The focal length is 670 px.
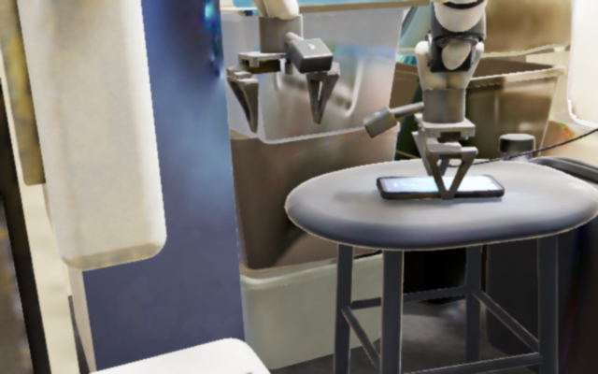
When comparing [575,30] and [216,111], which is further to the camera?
[575,30]

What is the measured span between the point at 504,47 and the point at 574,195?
430 mm

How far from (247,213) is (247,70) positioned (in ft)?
1.087

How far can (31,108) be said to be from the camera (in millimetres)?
538

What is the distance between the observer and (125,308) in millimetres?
1073

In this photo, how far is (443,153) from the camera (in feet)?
2.826

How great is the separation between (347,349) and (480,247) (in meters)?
0.289

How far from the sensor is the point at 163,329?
1109 millimetres

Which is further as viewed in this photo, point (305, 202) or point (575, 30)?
point (575, 30)

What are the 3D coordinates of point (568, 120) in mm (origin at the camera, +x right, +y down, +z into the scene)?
(608, -151, 1506)

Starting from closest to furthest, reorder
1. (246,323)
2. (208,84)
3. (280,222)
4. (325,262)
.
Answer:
1. (208,84)
2. (280,222)
3. (246,323)
4. (325,262)

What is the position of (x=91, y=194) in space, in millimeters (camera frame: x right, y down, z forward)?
(-171, 6, 549)

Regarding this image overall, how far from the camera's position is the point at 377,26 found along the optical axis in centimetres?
108.5

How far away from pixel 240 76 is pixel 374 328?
66.6 cm

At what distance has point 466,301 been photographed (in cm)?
118.8

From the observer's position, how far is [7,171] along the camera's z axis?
22.01 inches

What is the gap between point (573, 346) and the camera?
1.089 m

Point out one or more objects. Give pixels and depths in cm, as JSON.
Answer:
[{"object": "stool", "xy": [359, 205], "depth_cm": 91.7}, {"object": "black smartphone", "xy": [413, 187], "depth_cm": 92.6}]
